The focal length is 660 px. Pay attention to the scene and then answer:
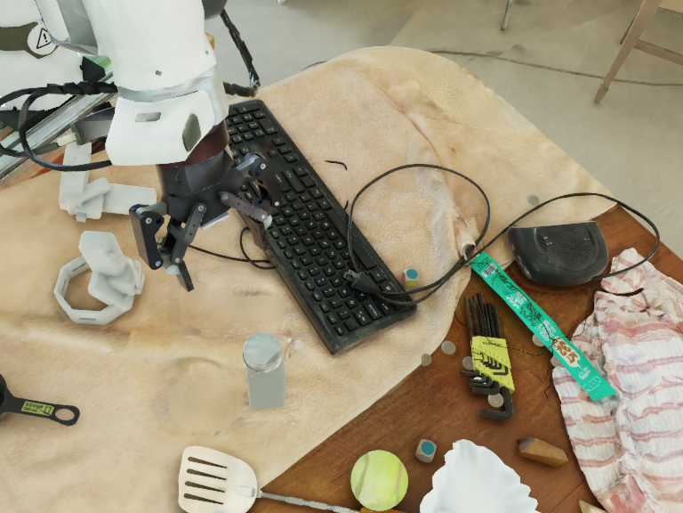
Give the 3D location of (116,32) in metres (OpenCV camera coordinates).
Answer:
(-0.171, -0.170, 0.503)

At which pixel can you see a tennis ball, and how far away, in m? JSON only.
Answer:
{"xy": [382, 468], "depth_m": 0.714}

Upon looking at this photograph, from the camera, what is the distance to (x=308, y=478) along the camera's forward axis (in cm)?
76.0

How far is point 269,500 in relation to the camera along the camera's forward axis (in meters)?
0.741

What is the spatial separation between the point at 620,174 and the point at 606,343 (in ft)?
5.001

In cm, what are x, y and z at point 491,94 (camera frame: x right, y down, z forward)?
(26.5, -28.6, 117.1)

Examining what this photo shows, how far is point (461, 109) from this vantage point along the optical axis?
1.140m

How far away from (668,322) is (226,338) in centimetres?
57.2

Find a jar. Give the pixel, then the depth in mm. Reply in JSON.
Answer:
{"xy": [265, 385], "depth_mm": 741}

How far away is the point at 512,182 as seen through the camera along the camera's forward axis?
1056 millimetres

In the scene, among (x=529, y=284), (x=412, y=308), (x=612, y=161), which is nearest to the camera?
(x=412, y=308)

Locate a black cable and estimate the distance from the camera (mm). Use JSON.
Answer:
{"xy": [361, 281], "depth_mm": 863}

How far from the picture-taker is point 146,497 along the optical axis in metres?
0.721

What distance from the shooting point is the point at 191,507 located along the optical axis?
2.309 feet

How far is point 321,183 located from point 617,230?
1.536 feet

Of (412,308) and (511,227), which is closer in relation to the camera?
(412,308)

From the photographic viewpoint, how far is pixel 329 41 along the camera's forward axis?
244.3 cm

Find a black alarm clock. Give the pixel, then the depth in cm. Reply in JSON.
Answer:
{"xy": [558, 258], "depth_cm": 92.2}

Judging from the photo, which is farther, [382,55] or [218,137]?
[382,55]

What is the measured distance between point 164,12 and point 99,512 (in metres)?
0.515

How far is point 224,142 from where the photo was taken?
0.593 meters
